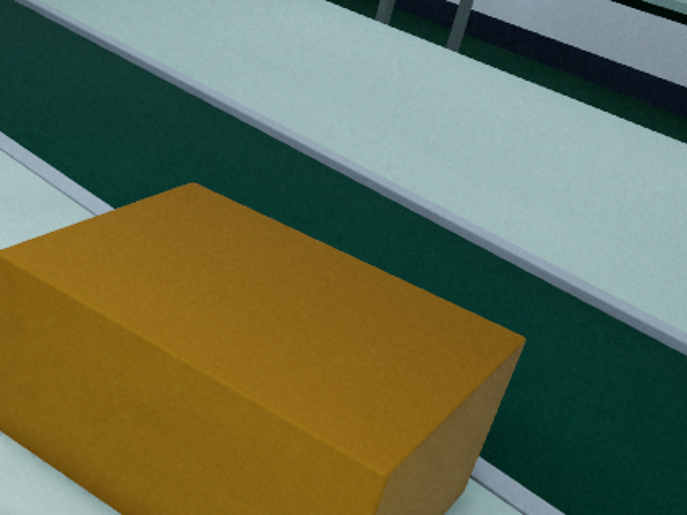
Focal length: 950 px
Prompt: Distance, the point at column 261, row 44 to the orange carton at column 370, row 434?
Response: 106.7 centimetres

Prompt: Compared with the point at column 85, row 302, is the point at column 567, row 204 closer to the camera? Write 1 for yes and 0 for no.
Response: 0

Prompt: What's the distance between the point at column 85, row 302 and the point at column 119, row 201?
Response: 39.5 centimetres

